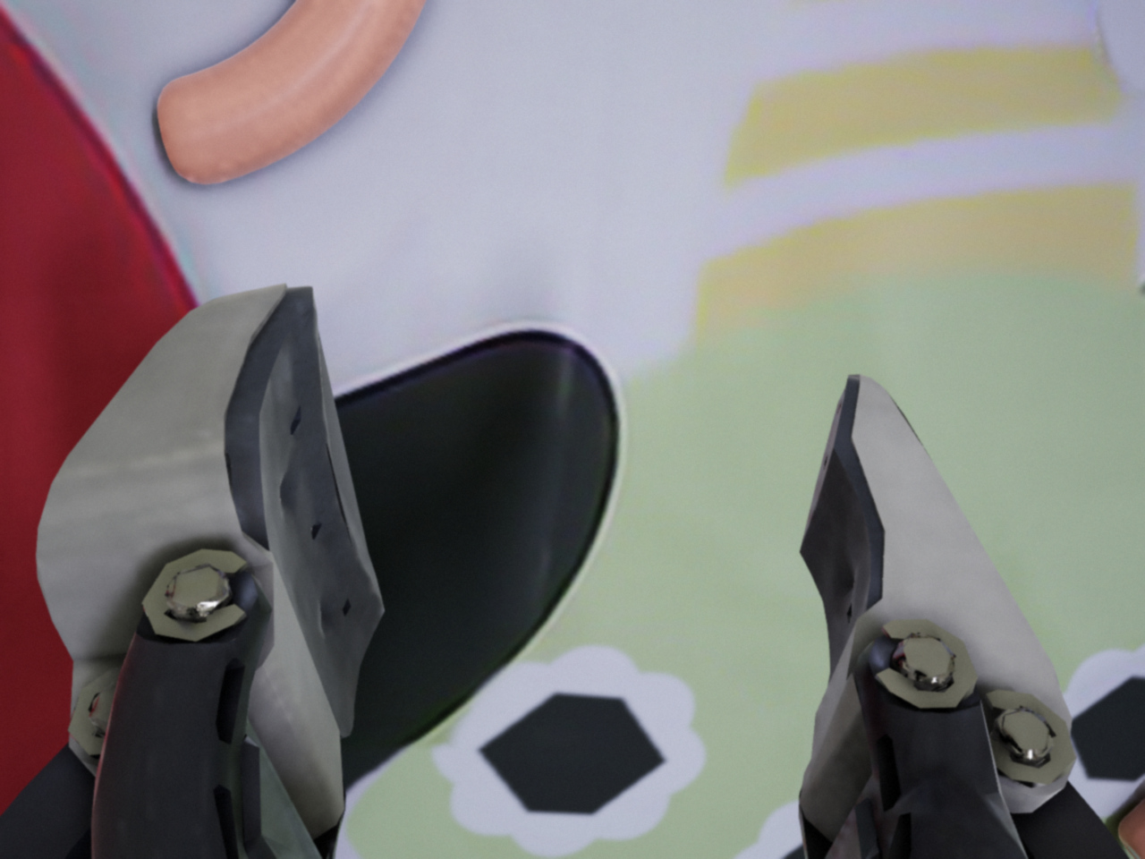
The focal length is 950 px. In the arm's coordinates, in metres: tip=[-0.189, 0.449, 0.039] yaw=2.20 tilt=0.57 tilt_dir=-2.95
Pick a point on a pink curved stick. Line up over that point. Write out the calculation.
Pink curved stick: at (323, 69)
Spot straight below the gripper: (505, 269)
Offset right in the picture ≈ -0.035 m
Offset up in the picture ≈ 0.039 m
Picture right, in the arm's axes = (cos(yaw), sin(yaw)) = (cos(2.20), sin(2.20)) = (-0.589, 0.808)
Picture up, in the arm's axes = (-sin(yaw), cos(yaw)) = (-0.808, -0.589)
Move = offset right × picture right + offset up × picture up = -0.035 × (-0.589, 0.808) + 0.039 × (-0.808, -0.589) = (-0.011, -0.051) m
Goal = tip + move = (-0.189, 0.449) + (-0.011, -0.051) = (-0.200, 0.398) m
Length of the move = √((-0.011)² + (-0.051)²) = 0.052 m
Lined up already (within 0.02 m)? 0.052 ≥ 0.02, so no
